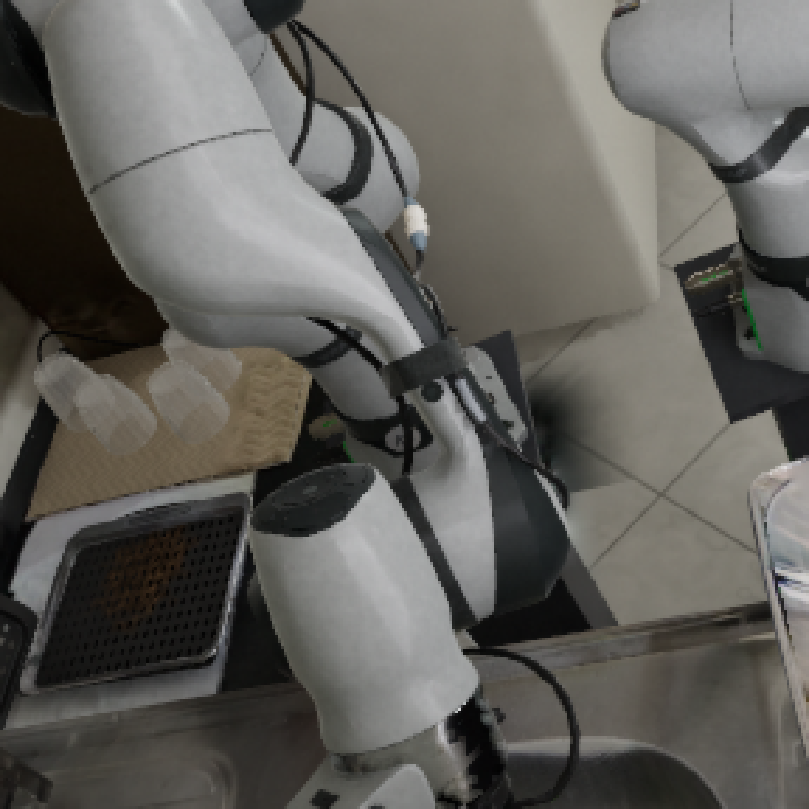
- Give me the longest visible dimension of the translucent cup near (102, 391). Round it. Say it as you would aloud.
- Eleven centimetres.
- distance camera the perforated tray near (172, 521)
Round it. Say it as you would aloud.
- One hundred sixty-two centimetres.
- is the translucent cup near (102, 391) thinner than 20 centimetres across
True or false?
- True.
